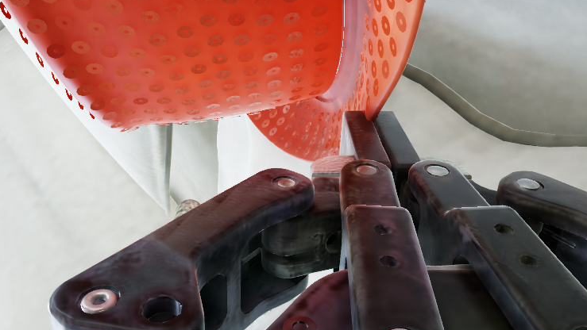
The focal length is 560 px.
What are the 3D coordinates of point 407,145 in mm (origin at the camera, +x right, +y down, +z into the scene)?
(29, -5, 144)

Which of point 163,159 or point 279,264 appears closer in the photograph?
point 279,264

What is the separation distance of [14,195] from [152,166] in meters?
0.39

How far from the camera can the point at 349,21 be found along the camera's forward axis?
0.17 meters

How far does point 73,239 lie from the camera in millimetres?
820

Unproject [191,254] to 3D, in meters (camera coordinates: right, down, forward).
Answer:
(-0.017, 0.015, 0.095)

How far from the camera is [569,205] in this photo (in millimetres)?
114

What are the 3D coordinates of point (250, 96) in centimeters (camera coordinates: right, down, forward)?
(-1.5, -2.3, 19.2)

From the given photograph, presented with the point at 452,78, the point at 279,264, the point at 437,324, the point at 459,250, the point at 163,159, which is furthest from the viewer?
the point at 163,159

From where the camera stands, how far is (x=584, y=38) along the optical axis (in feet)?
0.68

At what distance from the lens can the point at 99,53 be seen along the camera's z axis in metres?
0.16

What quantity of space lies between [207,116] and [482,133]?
0.12m

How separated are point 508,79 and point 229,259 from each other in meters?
0.20

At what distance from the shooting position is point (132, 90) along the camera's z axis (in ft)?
0.57

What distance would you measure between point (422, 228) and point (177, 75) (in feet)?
0.29

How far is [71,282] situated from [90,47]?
87 mm

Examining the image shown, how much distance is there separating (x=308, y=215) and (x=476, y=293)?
1.52 inches

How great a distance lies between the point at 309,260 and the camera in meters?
0.12

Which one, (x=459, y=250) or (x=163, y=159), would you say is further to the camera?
(x=163, y=159)

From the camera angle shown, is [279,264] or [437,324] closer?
[437,324]

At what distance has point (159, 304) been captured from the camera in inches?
3.36

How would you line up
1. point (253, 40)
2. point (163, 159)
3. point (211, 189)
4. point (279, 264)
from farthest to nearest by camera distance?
point (211, 189), point (163, 159), point (253, 40), point (279, 264)

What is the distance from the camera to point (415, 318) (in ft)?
0.25
